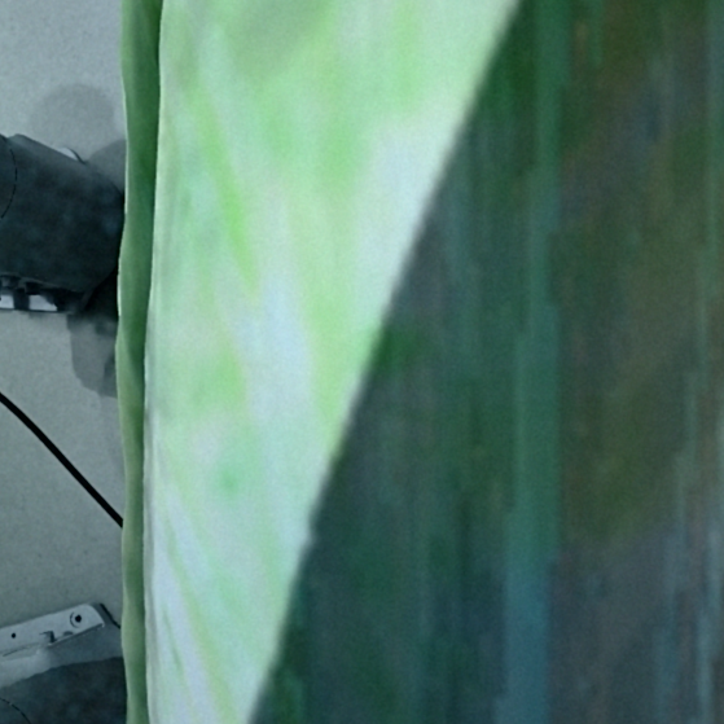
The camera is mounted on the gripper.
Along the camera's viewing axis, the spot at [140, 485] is 7.6 cm out.
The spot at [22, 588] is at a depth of 71.2 cm.
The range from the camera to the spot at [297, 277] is 4.5 cm.
